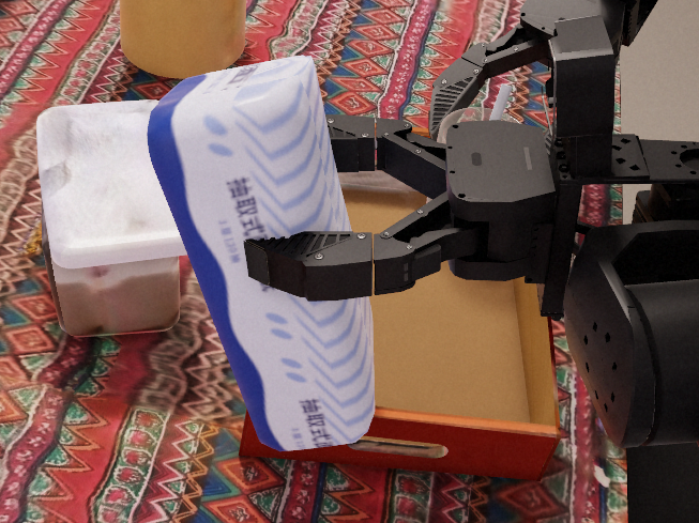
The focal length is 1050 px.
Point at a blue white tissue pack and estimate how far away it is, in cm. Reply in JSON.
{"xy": [218, 166], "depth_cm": 53.9}
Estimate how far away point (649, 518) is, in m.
1.201
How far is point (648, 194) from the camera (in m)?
0.577
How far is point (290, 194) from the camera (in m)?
0.554
